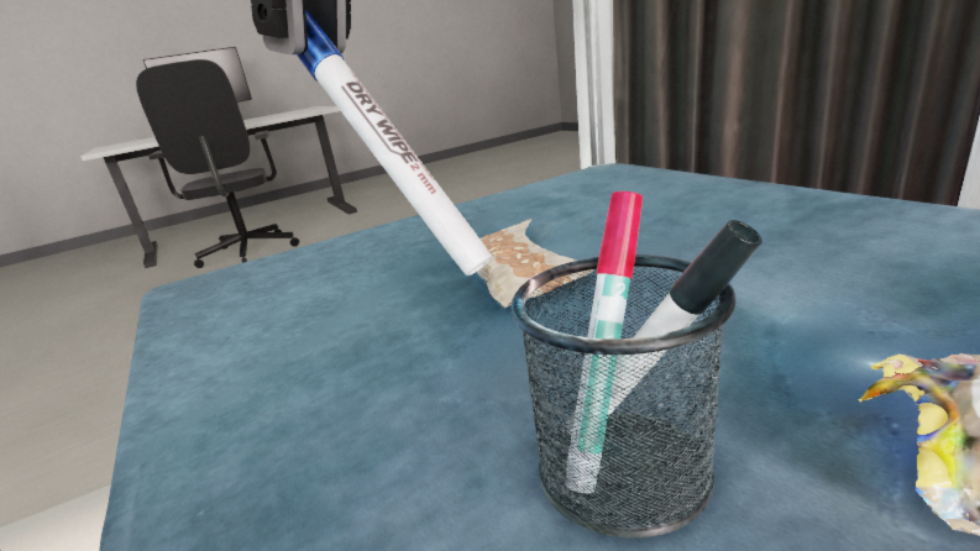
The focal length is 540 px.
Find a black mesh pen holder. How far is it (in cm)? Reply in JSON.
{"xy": [608, 514], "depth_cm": 24.4}
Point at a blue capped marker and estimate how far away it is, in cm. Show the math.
Location: (457, 235)
Edge pixels: (322, 59), (480, 267)
Span in pixels = √((480 - 322)² + (267 - 59)²) = 261 px
True span ≈ 11.4 cm
Depth = focal length · true span / span in pixels = 540 · 11.4 / 261 = 23.6 cm
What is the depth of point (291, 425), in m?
0.35
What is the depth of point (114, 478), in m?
0.33
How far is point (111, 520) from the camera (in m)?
0.30
